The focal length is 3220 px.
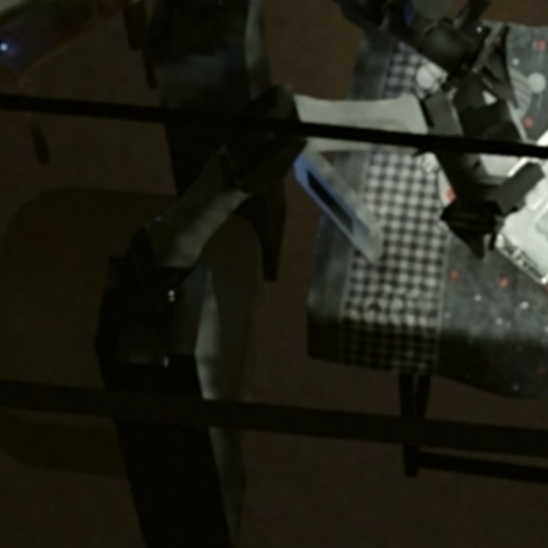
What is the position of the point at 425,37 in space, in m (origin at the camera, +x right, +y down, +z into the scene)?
(0.208, -0.324, 4.403)

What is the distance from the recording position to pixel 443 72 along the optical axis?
180.14 inches

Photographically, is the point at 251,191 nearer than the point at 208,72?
Yes

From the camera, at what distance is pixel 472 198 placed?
4282 mm

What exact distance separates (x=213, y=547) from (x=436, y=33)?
40.57 inches

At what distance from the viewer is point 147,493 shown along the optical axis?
485.9 centimetres

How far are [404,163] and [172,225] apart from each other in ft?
1.369

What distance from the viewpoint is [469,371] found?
4.434 metres

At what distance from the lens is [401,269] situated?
4.432 meters

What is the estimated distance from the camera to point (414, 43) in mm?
4399

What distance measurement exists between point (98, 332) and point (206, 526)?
61.6cm

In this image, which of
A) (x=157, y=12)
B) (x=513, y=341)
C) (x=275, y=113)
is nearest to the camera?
(x=275, y=113)

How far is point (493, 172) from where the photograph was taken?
4496 mm

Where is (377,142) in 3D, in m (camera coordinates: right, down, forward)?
(0.104, -0.132, 3.228)

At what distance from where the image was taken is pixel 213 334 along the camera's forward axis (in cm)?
457.0

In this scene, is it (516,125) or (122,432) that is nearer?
(516,125)

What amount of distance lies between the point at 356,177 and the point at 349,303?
200 mm
